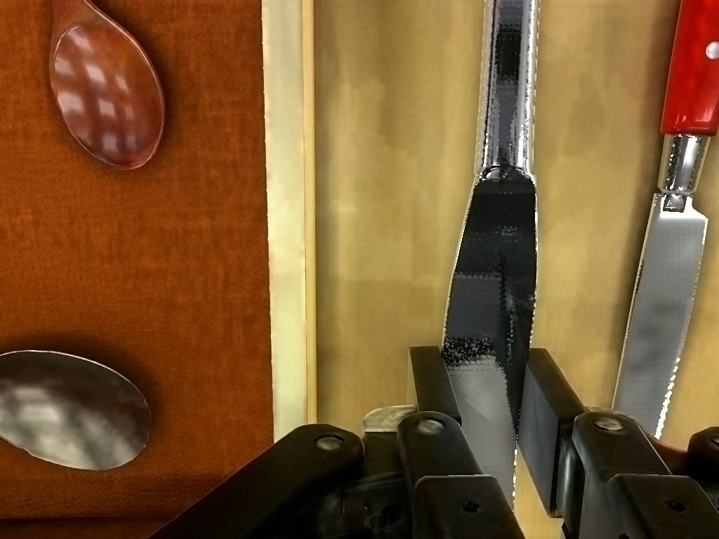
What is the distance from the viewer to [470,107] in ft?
0.581

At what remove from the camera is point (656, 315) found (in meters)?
0.188

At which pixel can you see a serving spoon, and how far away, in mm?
[116, 416], 328 mm

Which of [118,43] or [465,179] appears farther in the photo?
[118,43]

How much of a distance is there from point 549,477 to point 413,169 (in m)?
0.083

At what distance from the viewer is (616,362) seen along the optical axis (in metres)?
0.198

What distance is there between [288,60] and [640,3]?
90 millimetres

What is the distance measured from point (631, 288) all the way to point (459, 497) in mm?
115

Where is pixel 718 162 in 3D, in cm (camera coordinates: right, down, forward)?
(9.3, -2.8, 18.1)

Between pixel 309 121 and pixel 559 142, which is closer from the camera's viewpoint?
pixel 309 121

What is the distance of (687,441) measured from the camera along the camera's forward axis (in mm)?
206

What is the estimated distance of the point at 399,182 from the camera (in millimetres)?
183

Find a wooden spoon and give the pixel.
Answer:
(81, 64)

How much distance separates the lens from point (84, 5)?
0.270 metres

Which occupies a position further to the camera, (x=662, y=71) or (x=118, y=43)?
(x=118, y=43)

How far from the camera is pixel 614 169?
0.596 feet

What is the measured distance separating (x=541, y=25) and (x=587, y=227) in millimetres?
53

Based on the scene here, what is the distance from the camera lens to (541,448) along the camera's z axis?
0.474 feet

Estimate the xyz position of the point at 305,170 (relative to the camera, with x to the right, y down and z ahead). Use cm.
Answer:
(-1.1, -2.1, 15.0)
